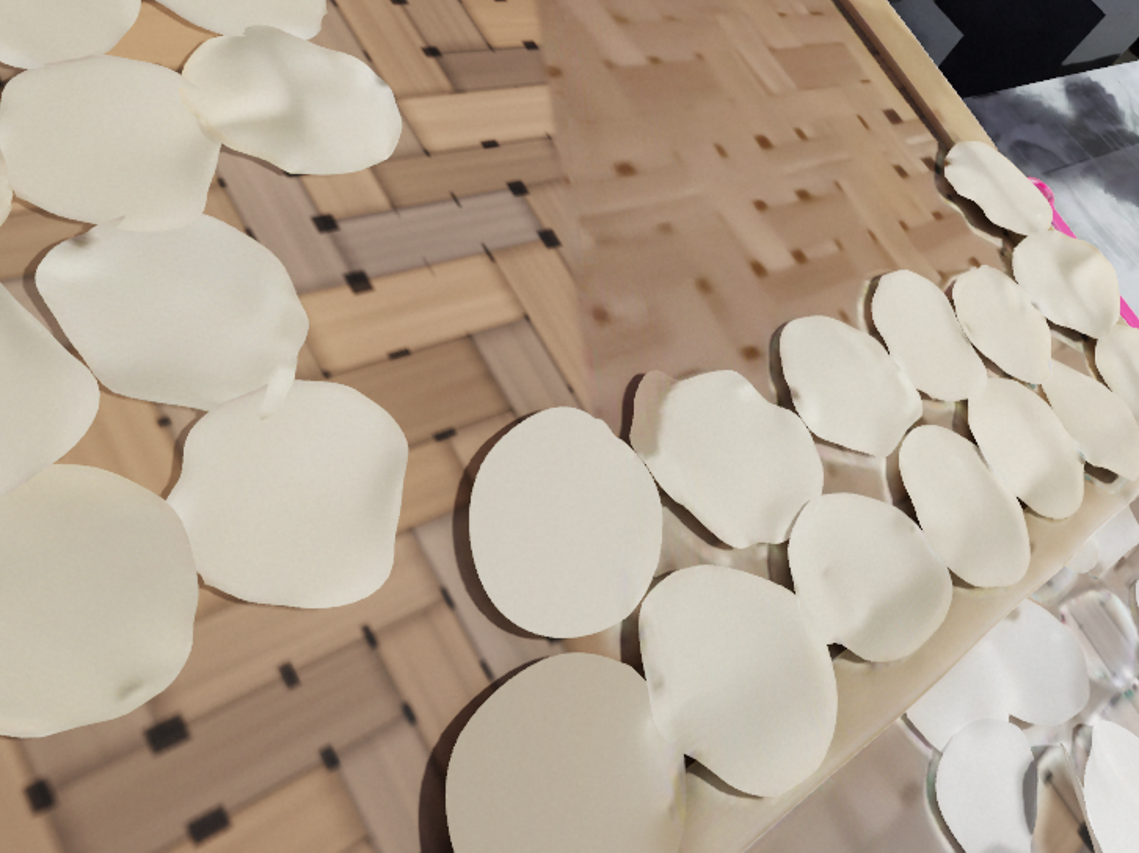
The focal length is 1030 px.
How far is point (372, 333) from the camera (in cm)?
27.9
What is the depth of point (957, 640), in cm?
32.7
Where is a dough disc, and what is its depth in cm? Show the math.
Pixel: (727, 706)
Edges: (720, 566), (762, 796)
Span in the image = sqrt((762 - 720)^2 + (796 - 566)^2) = 234 px
Real span: about 6.2 cm
Distance from the camera = focal length * real span / span in the image = 1030 * 6.2 / 234 = 27.3 cm
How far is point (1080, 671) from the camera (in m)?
0.37
